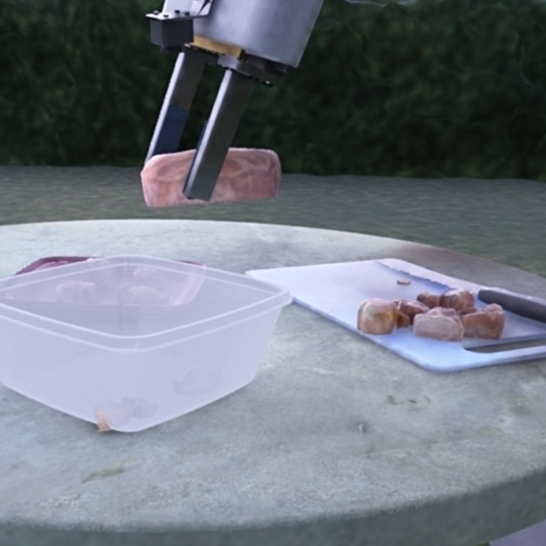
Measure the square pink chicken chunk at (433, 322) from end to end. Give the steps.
Physical size ≈ 3.7 cm
Endpoints: (413, 321), (462, 325)
Apparent size = √((462 − 413)² + (325 − 321)²) = 49 px
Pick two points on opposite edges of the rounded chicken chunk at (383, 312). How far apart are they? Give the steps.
Physical size ≈ 2.9 cm
Endpoints: (383, 299), (383, 335)
Apparent size = 335 − 299 = 36 px
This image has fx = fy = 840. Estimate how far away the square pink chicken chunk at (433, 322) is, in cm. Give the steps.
Depth = focal length × physical size ÷ apparent size = 840 × 3.7 ÷ 49 = 63.4 cm
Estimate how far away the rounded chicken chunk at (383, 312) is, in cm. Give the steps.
Depth = focal length × physical size ÷ apparent size = 840 × 2.9 ÷ 36 = 67.7 cm
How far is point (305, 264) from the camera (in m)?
0.909
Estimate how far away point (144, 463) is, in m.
0.451
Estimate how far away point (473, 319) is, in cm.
65.8
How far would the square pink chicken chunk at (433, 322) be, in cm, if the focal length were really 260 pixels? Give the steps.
Depth = focal length × physical size ÷ apparent size = 260 × 3.7 ÷ 49 = 19.6 cm
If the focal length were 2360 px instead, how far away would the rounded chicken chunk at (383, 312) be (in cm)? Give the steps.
Depth = focal length × physical size ÷ apparent size = 2360 × 2.9 ÷ 36 = 190.1 cm
